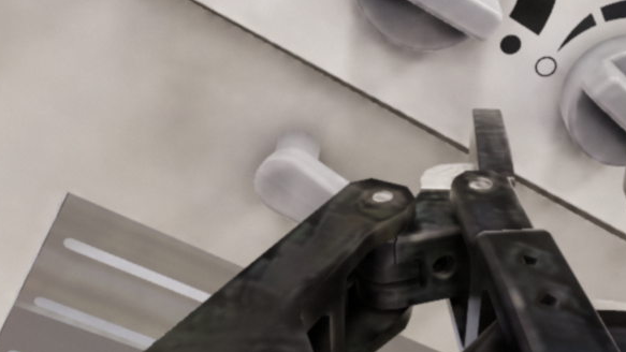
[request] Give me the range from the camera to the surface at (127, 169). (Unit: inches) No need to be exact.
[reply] ~9 in.
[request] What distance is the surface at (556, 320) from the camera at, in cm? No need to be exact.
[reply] ~8 cm.
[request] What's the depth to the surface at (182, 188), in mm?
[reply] ~229 mm.
